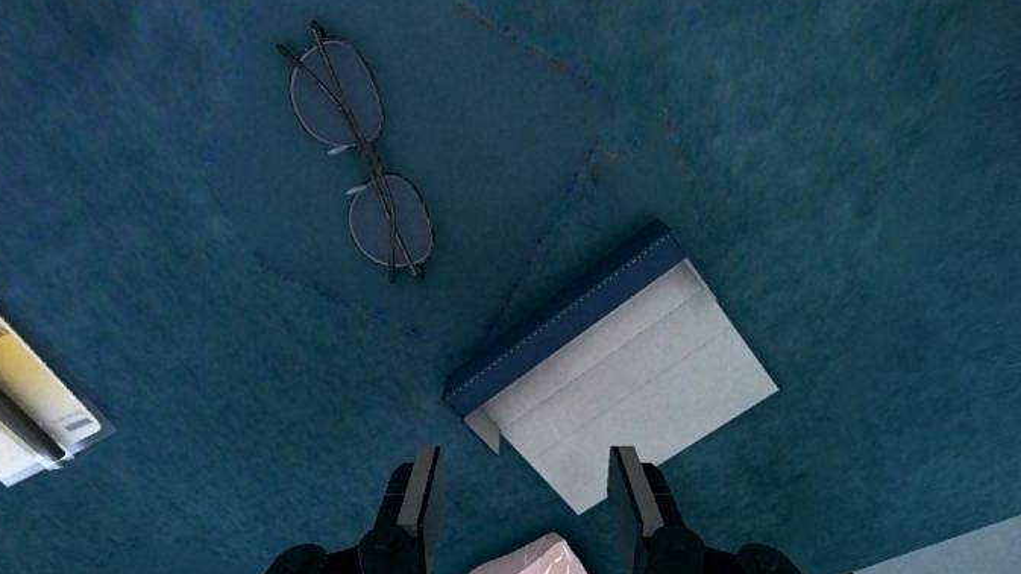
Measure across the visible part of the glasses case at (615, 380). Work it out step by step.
True size ~ 15.6 cm
Edge pixels: (519, 453), (723, 300)
Apparent size = sqrt((723 - 519)**2 + (453 - 300)**2) = 255 px
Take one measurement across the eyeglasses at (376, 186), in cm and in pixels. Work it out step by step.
True size ~ 12.7 cm
Edge pixels: (311, 44), (419, 280)
Apparent size = sqrt((419 - 311)**2 + (280 - 44)**2) = 260 px
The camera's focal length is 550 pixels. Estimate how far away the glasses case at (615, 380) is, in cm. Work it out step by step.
Depth = focal length * true size / apparent size = 550 * 15.6 / 255 = 33.6 cm
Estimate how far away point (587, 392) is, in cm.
33.6
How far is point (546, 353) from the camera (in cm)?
29.7
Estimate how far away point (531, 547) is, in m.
0.375
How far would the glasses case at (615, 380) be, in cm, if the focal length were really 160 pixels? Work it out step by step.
Depth = focal length * true size / apparent size = 160 * 15.6 / 255 = 9.8 cm
